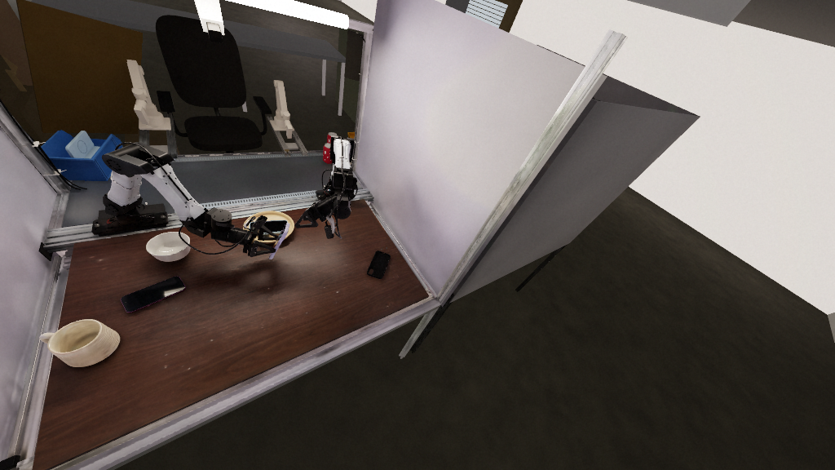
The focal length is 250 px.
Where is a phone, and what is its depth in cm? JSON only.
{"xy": [159, 293], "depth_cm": 84.6}
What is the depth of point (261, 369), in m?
0.790
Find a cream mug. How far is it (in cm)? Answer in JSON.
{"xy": [73, 342], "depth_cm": 70.0}
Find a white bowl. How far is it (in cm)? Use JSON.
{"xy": [157, 246], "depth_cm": 93.1}
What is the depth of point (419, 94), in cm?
102.2
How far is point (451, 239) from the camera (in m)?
1.065
